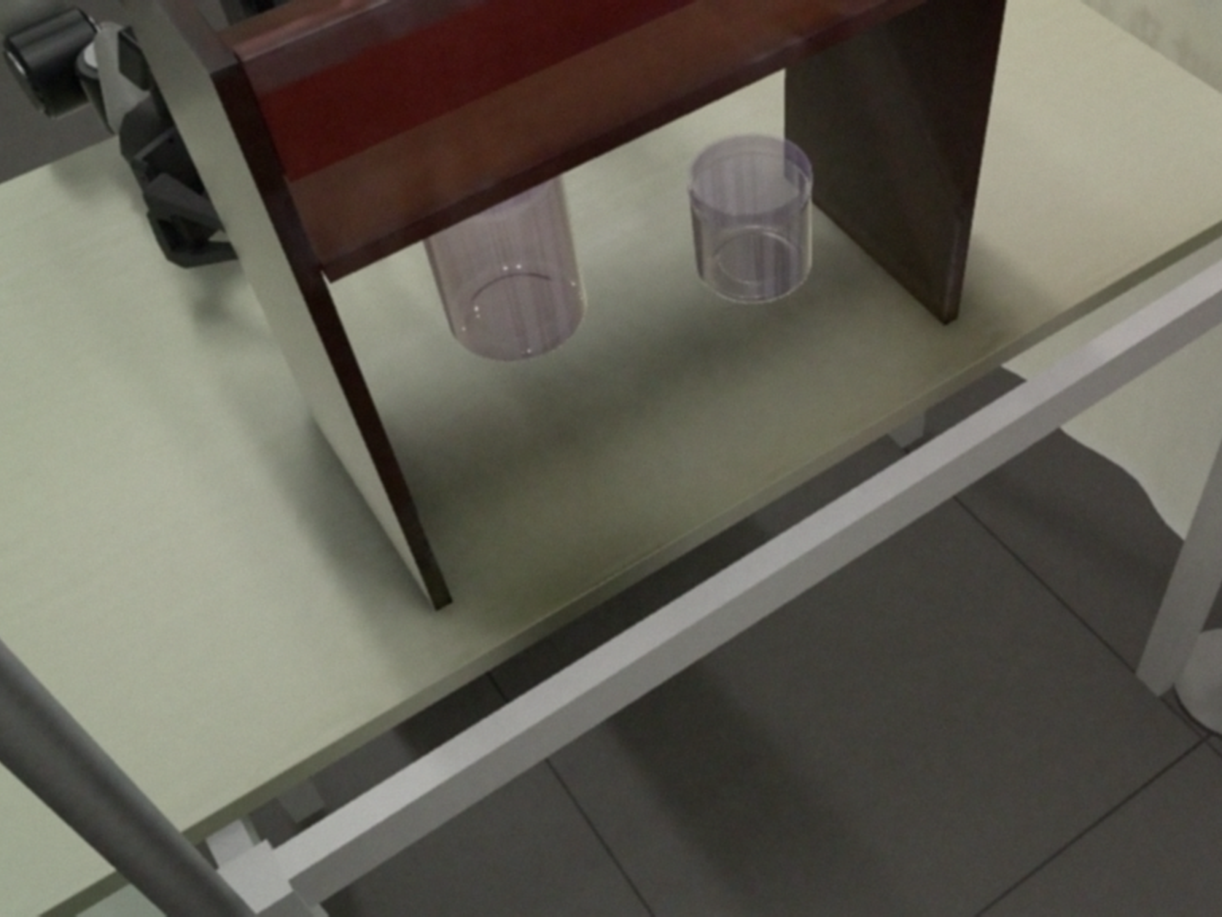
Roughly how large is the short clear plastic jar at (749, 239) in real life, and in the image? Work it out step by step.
Actual span ≈ 11.3 cm
Endpoints: (749, 132), (749, 304)
Span in pixels = 304 - 132 = 172 px
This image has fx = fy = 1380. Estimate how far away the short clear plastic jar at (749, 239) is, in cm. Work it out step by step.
Depth = focal length * actual span / span in pixels = 1380 * 11.3 / 172 = 90.7 cm
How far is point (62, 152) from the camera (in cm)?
225.9
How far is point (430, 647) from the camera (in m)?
0.786
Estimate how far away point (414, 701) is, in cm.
77.1
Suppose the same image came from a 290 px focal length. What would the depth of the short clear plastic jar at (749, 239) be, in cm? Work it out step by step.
Depth = focal length * actual span / span in pixels = 290 * 11.3 / 172 = 19.1 cm
